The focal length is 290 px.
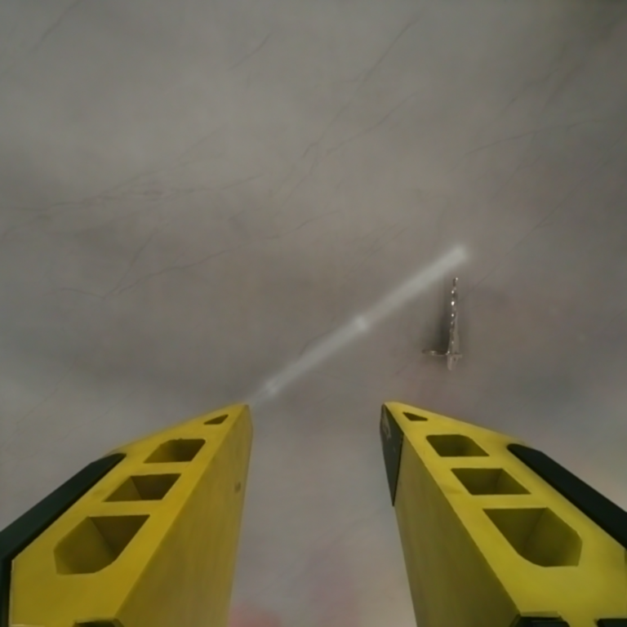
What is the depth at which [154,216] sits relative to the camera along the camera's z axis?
11.4cm

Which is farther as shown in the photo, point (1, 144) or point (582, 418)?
point (582, 418)

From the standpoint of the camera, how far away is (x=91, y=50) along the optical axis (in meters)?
0.094

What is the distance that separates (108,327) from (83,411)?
0.049 metres

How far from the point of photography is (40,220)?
4.32 inches

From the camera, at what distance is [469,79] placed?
11.1cm

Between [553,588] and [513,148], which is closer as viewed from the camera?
[553,588]

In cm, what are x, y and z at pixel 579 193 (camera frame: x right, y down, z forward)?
(12.1, -5.5, 13.3)

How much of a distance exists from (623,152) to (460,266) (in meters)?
0.083

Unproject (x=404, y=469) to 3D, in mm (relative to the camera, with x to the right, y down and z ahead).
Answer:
(22, 38, 72)

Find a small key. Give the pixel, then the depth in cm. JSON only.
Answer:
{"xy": [455, 340], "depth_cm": 14.2}

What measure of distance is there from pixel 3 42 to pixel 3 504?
0.209 meters

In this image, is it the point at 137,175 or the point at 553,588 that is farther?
the point at 137,175

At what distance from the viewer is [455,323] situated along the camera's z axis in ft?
0.457

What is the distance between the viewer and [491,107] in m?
0.115

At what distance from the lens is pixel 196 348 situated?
5.38 inches

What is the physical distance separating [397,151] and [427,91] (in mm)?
23

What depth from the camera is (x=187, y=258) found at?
4.78 inches
